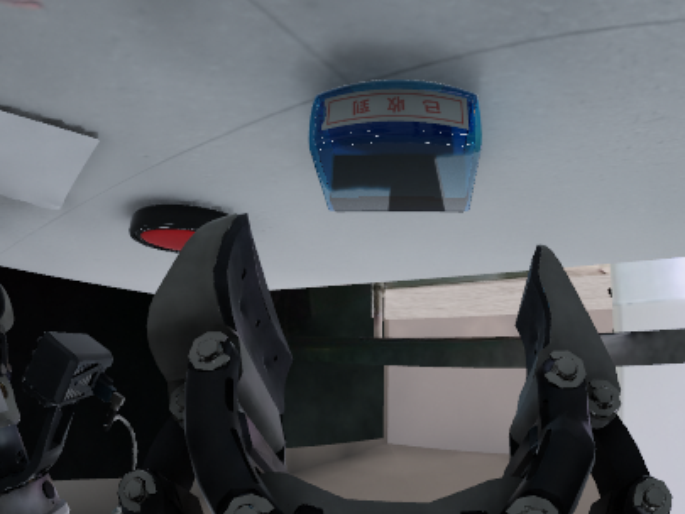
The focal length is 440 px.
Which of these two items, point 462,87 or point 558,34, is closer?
point 558,34

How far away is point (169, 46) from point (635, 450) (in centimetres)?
14.1

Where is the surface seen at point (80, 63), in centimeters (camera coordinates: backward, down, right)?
(-9.9, -5.2, -7.3)

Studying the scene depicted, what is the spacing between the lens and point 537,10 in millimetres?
77

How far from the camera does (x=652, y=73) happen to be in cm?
8.7

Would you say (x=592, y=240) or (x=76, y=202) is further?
(x=592, y=240)

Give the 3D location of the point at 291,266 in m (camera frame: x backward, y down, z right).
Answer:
(-0.377, 0.008, -0.044)

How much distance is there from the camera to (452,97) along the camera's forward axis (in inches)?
4.18

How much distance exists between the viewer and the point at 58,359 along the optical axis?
204 mm

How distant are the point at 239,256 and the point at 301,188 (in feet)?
0.33

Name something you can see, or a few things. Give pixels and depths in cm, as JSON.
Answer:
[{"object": "blue plastic stamp", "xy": [401, 120], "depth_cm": 10.4}]

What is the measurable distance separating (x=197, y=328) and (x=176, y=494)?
3.4cm

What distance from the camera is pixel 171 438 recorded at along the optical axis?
8.7cm

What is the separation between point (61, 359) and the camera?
0.20 metres

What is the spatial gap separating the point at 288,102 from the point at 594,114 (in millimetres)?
91

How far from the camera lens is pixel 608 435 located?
0.247ft

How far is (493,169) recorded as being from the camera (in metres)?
0.16
